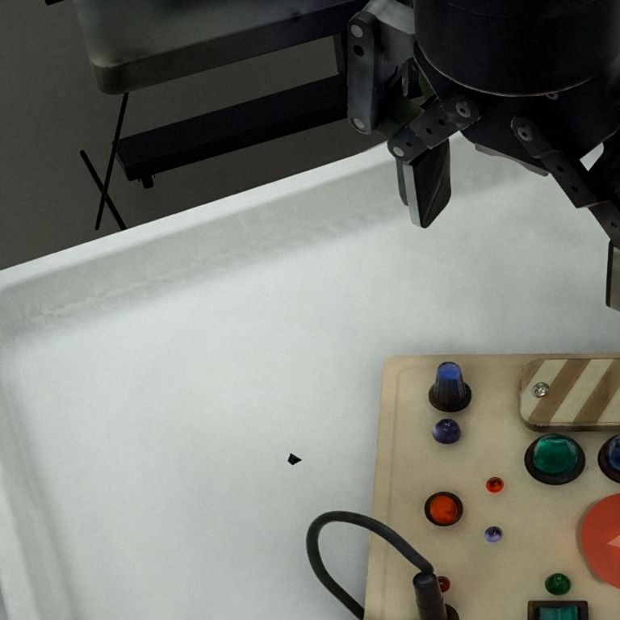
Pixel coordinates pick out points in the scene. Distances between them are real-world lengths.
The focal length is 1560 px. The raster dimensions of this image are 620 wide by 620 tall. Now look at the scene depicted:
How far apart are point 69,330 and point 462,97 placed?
249mm

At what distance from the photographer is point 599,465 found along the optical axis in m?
0.594

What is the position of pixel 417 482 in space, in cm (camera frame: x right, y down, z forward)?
(4.2, 6.7, 60.1)

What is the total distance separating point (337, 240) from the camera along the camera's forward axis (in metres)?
0.737

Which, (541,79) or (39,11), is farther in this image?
(39,11)

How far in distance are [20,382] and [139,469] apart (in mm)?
79

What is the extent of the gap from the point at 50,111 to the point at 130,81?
1.183 metres

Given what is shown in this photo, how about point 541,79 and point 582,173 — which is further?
point 582,173

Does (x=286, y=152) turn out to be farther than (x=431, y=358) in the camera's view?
Yes

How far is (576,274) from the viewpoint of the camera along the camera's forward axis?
0.703 meters

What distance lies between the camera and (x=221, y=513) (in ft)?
2.102

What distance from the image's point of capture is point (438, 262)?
71.9cm

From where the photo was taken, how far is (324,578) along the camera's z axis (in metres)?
0.574

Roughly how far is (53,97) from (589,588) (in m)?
1.552

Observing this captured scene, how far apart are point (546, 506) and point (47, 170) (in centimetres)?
140.8

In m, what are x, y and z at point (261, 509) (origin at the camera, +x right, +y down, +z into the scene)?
(-0.020, 0.082, 0.639)

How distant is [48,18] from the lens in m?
2.117

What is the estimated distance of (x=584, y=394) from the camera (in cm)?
61.3

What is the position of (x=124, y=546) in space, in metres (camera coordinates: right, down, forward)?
(-0.076, 0.097, 0.636)

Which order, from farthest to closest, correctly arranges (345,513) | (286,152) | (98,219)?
1. (286,152)
2. (98,219)
3. (345,513)

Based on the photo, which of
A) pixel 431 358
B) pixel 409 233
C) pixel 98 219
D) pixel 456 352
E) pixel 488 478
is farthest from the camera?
pixel 98 219

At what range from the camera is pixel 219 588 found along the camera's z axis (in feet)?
2.023

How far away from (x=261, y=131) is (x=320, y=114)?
72 mm
